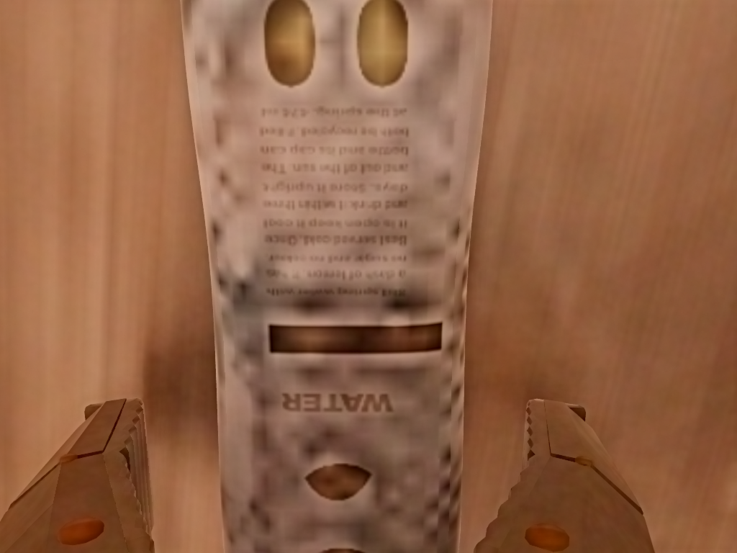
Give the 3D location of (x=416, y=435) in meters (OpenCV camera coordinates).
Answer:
(0.010, 0.033, 0.149)

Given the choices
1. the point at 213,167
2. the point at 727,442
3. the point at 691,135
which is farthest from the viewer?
the point at 727,442

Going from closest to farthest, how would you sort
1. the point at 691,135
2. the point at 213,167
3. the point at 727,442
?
1. the point at 213,167
2. the point at 691,135
3. the point at 727,442

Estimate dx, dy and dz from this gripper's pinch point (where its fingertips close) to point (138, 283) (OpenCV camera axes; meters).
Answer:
(-0.056, -0.040, 0.011)

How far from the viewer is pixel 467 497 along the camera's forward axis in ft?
0.712

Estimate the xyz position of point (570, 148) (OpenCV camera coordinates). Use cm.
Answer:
(5.3, -3.3, 18.7)

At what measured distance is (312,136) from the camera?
13.0cm

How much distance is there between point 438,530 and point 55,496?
0.079m

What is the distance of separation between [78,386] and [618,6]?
17.8cm

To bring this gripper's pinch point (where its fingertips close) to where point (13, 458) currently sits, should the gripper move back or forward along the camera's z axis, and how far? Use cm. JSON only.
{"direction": "forward", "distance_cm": 2.7}

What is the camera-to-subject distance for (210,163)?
0.135 m

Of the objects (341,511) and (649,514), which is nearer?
(341,511)

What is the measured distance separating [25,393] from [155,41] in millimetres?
107

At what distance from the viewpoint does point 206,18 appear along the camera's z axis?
0.414 ft

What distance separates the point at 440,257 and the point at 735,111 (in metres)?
0.100

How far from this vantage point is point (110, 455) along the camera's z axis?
13.9 centimetres

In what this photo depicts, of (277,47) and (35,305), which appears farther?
(35,305)

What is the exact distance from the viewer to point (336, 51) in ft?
0.412

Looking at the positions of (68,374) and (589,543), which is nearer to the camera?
(589,543)

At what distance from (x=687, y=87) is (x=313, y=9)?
10.8 centimetres

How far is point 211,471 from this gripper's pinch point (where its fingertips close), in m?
0.051

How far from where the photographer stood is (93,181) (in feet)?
0.624

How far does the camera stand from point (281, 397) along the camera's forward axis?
0.146m

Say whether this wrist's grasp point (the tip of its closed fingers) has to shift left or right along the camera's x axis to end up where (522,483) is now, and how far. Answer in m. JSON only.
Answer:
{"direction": "right", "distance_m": 0.035}

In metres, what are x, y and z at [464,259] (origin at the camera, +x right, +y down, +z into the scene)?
(0.019, -0.003, 0.144)

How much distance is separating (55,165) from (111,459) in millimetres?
89

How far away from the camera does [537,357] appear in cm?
20.4
